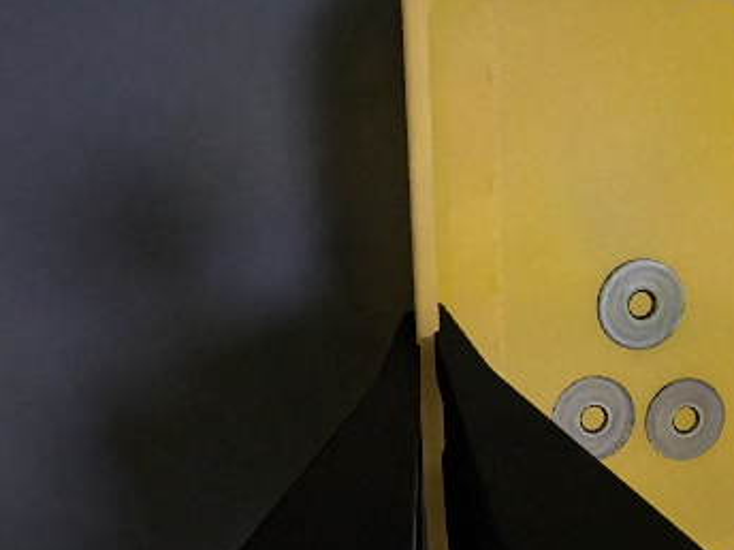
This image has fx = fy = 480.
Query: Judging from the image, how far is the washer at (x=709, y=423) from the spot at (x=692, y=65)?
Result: approx. 127 mm
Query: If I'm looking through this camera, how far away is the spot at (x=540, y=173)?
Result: approx. 155 mm
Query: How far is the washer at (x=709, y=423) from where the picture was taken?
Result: approx. 170 mm
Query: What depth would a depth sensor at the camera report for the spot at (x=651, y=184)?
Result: approx. 158 mm
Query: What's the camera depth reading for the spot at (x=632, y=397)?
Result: approx. 169 mm
